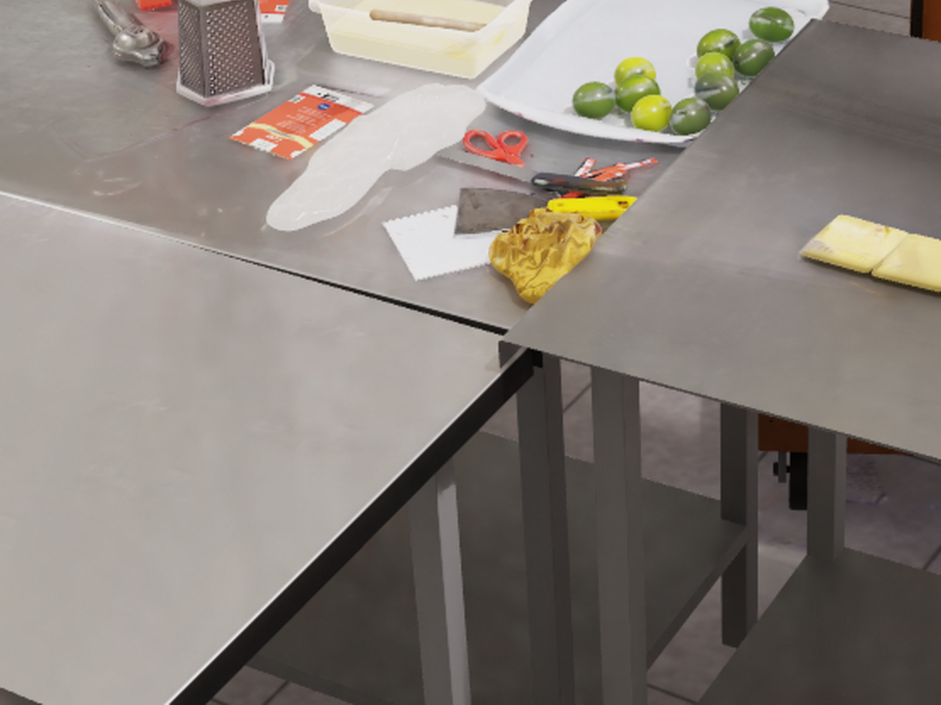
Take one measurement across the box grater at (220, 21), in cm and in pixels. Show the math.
True size ≈ 10.7 cm
Opposite edges: (178, 21), (261, 21)
Apparent size = 261 - 178 = 83 px
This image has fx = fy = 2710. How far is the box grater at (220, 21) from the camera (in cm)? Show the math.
Depth = focal length * true size / apparent size = 2710 * 10.7 / 83 = 349.4 cm
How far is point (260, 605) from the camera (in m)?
2.616
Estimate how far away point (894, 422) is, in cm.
270.1
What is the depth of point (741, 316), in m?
2.886
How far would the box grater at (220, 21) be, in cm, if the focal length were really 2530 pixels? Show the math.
Depth = focal length * true size / apparent size = 2530 * 10.7 / 83 = 326.2 cm
